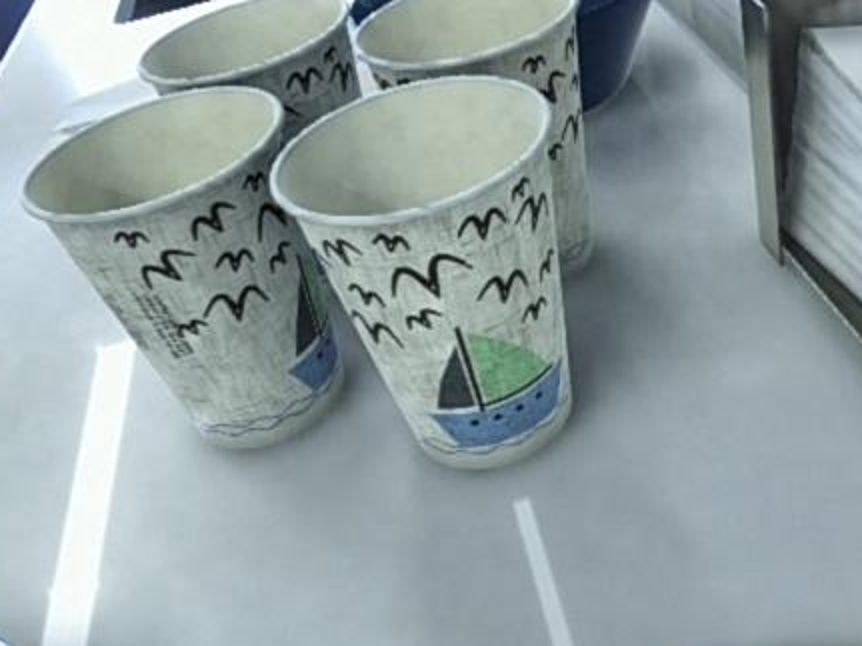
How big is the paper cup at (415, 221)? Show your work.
Actual size: about 12.8 cm
Edges: (407, 84), (431, 455)
Size in pixels = sqrt((431 - 407)^2 + (455 - 84)^2) = 372 px
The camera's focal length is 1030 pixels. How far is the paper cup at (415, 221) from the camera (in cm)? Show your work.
Depth = focal length * actual size / size in pixels = 1030 * 12.8 / 372 = 35.4 cm
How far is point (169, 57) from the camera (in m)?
0.437
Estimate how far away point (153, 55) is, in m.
0.427
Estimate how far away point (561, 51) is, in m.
0.380
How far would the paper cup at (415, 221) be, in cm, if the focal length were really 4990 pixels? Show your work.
Depth = focal length * actual size / size in pixels = 4990 * 12.8 / 372 = 171.7 cm
